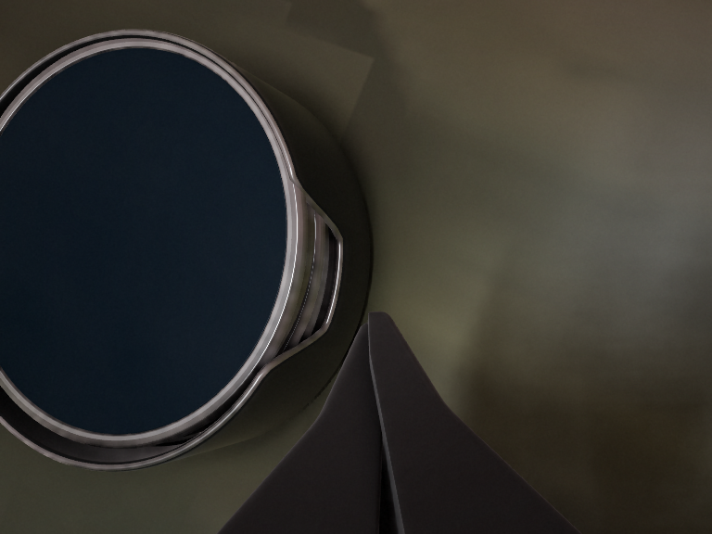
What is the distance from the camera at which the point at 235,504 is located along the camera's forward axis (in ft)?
0.759

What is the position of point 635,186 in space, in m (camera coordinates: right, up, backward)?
(0.070, 0.020, -0.196)

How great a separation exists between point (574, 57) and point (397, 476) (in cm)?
15.9

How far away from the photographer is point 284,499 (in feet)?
0.246

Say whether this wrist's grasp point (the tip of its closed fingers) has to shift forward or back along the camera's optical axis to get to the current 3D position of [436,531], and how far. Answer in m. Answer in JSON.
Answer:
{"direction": "back", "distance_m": 0.062}

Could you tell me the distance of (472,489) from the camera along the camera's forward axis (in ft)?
0.236

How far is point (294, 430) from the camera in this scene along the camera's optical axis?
0.741 feet

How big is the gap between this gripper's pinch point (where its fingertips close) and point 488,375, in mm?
87

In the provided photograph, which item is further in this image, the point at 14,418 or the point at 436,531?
the point at 14,418

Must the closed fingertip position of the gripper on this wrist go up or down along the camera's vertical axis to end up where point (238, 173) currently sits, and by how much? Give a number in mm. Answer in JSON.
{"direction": "up", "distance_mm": 35}

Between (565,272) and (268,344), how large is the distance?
79 millimetres

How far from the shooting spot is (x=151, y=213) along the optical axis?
0.196 meters

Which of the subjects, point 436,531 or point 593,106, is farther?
point 593,106

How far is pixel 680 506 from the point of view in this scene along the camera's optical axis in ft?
0.615

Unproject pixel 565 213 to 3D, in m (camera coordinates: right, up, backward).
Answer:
(0.054, 0.014, -0.202)

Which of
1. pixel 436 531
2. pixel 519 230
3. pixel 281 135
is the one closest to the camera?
pixel 436 531

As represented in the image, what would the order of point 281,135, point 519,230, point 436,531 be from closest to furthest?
point 436,531, point 281,135, point 519,230

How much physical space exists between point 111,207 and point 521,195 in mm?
107

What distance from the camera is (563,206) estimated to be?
0.202m

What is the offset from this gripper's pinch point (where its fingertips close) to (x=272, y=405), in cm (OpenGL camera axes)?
(-2.4, -2.2, -7.0)

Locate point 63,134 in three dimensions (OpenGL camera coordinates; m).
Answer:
(-0.078, 0.035, -0.208)

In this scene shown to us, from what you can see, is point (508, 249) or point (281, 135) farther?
point (508, 249)

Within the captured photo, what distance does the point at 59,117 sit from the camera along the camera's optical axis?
0.684 feet

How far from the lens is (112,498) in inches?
9.74

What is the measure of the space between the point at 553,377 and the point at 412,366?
0.364ft

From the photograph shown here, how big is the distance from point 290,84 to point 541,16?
7.5 centimetres

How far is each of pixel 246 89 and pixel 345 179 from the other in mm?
39
